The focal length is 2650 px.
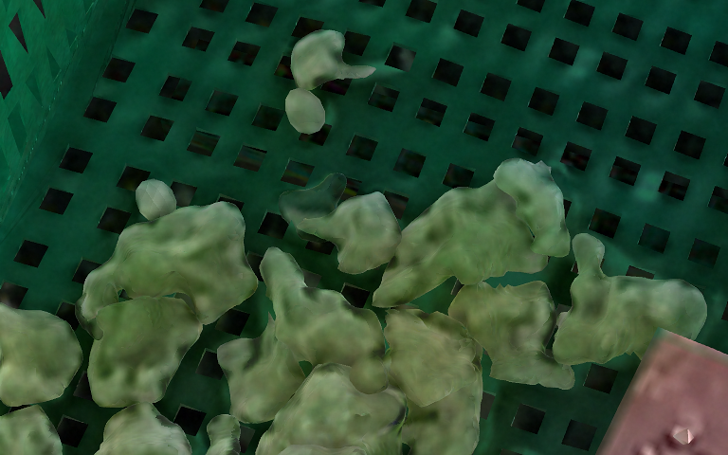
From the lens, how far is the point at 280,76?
3.477 feet

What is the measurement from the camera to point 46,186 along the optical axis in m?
1.03

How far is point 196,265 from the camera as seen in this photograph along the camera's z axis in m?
0.97

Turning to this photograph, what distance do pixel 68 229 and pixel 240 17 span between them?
0.11m

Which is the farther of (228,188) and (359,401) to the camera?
(228,188)

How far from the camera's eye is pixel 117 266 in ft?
3.23

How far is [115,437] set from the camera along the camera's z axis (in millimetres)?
952

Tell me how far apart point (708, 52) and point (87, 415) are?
28.1 centimetres

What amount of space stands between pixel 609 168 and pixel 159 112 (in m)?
0.18

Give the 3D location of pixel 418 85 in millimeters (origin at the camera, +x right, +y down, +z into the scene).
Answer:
(21, -56, 1040)

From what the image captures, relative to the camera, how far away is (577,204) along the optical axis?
1.01 metres

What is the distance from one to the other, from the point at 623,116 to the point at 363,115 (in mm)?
101

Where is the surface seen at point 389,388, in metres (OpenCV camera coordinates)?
(0.009, 0.057, 0.939)

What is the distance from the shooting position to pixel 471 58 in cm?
104.4

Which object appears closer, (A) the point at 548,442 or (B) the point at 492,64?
(A) the point at 548,442

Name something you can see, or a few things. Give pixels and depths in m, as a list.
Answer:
- green vegetable scrap (472, 252): 0.955 m
- cut floret (191, 256): 0.974 m

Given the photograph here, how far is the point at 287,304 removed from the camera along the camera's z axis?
0.96m
